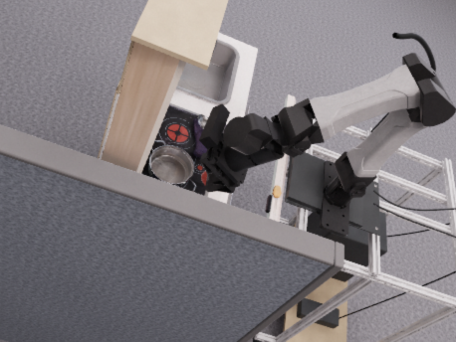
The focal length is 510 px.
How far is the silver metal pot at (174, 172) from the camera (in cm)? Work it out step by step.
Physical size ~ 10.1 cm
Edges: (150, 156), (193, 172)
Size in pixels = sqrt((193 - 150)**2 + (172 - 156)**2) = 46 px
Depth = focal length * physical size / size in pixels = 510 * 10.1 / 46 = 112.0 cm
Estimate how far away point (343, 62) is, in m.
2.723
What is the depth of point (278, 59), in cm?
252.7
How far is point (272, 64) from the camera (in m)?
2.487
